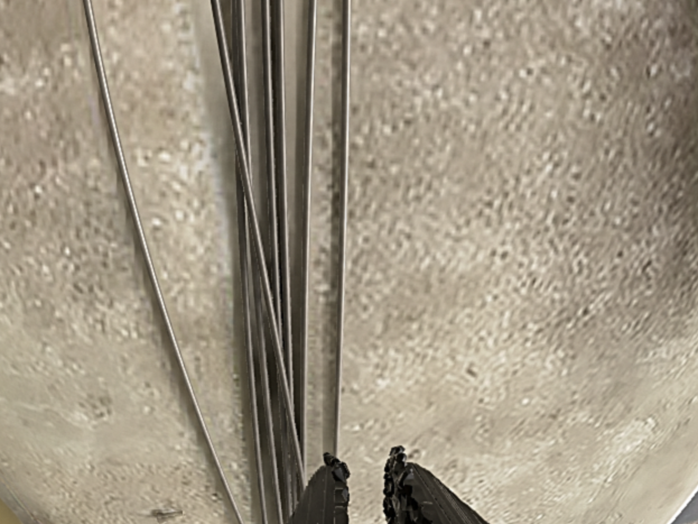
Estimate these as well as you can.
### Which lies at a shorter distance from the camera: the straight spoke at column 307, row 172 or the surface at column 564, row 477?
the straight spoke at column 307, row 172

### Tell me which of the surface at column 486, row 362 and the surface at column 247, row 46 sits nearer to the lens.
the surface at column 247, row 46

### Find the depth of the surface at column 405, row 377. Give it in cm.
16.5cm

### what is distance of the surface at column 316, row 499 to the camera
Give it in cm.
7.2cm

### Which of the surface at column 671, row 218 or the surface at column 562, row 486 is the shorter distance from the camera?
the surface at column 671, row 218

